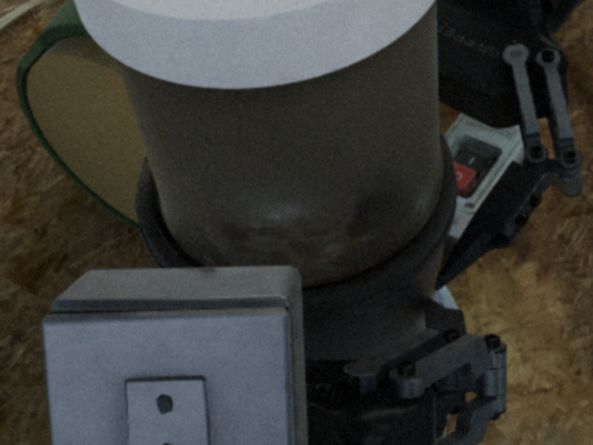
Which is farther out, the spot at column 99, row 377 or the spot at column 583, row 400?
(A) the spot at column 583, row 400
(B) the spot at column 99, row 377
A
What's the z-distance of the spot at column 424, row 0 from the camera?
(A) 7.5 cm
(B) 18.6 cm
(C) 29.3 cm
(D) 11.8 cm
C
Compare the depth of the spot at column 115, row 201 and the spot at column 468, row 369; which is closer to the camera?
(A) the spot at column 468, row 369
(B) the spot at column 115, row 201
A
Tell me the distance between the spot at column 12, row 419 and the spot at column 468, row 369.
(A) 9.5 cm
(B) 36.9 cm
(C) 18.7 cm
B
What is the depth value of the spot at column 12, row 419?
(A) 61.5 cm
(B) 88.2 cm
A
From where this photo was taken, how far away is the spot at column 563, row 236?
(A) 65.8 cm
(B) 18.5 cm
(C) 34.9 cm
A
